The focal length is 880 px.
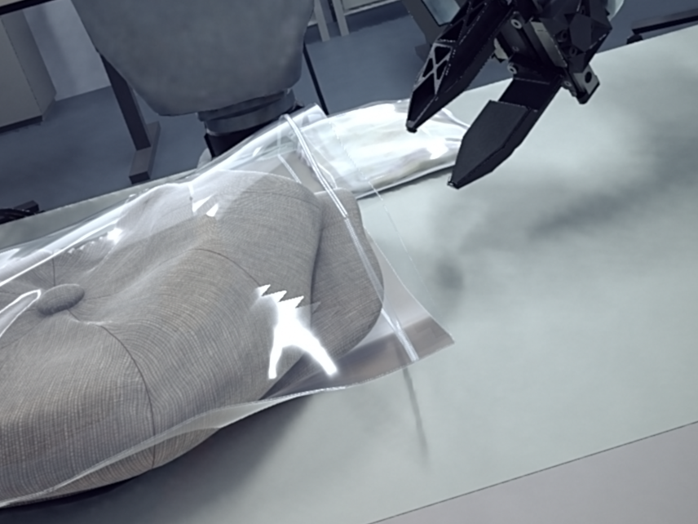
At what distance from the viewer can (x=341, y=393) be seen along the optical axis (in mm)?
343

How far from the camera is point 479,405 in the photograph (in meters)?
0.314

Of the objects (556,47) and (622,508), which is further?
(556,47)

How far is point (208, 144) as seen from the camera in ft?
2.645

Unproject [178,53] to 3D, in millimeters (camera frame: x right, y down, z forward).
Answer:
(-135, -165, 702)

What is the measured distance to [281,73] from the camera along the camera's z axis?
728 millimetres

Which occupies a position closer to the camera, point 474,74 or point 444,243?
point 474,74

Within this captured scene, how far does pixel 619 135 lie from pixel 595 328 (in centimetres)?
19.2

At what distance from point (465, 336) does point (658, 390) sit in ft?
0.274

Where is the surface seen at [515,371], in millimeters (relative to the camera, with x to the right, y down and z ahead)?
(62, 40, 326)

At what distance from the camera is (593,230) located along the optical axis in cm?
40.4

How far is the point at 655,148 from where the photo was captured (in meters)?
0.465

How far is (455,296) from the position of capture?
38.4 centimetres

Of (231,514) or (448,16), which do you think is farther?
(448,16)

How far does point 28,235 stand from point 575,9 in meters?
0.388

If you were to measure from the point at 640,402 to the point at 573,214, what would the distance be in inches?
5.84

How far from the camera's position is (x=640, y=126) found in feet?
1.629

